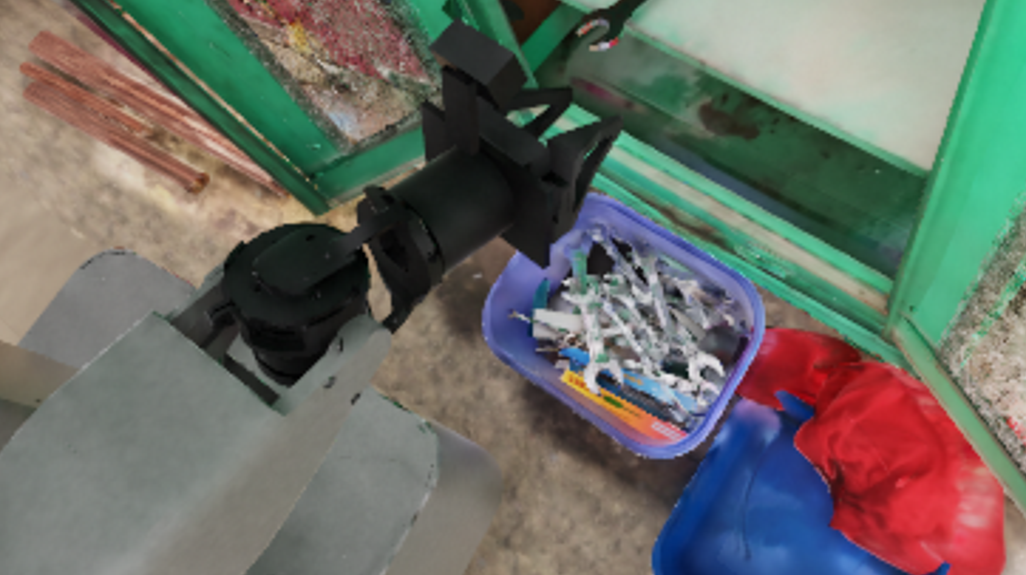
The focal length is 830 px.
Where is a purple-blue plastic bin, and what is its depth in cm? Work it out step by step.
Pixel: (520, 352)
Endpoints: (513, 258), (733, 391)
Apparent size = sqrt((733 - 513)^2 + (391 - 258)^2) = 257 px
Actual size ≈ 30.4 cm
Depth = focal length * actual size / apparent size = 830 * 30.4 / 257 = 98.2 cm
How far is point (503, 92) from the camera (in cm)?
41.9
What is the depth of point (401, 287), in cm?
46.6
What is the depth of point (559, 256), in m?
1.05
